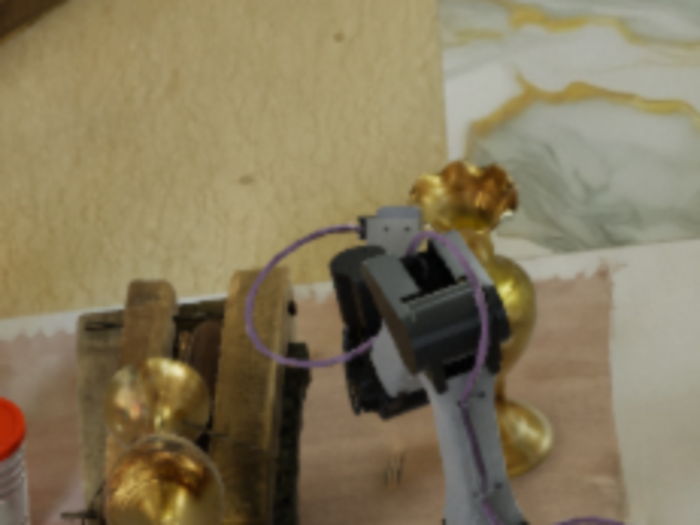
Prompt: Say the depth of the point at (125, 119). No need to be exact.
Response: 5.2 m

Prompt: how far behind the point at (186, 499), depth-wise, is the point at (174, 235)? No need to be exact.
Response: 0.9 m

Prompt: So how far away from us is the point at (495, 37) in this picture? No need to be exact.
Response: 5.2 m

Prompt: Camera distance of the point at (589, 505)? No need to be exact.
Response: 4.6 m

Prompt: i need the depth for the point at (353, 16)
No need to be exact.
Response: 5.3 m

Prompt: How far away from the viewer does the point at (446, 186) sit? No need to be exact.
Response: 4.5 m

